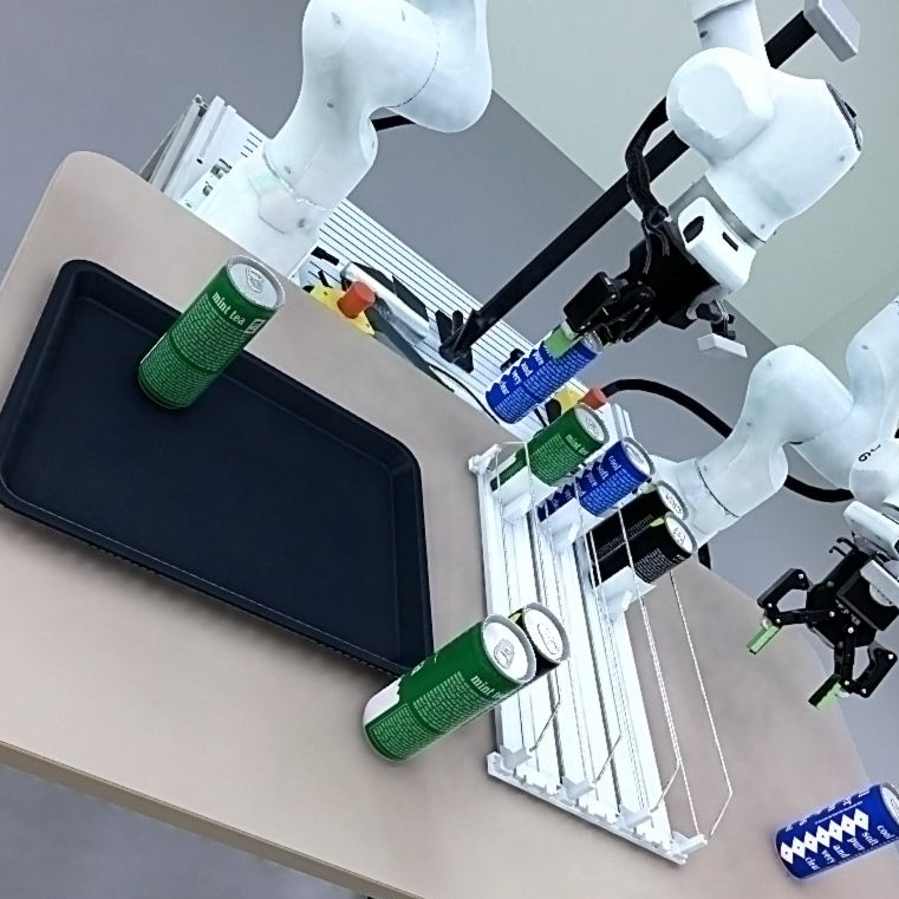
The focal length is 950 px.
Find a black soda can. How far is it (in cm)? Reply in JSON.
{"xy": [664, 535], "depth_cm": 101.0}
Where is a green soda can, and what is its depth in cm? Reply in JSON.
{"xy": [548, 445], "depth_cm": 99.5}
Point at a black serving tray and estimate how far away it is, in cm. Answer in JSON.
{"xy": [341, 565], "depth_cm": 80.3}
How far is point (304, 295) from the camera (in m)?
1.04
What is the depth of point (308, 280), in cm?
140.4
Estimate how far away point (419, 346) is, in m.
1.52
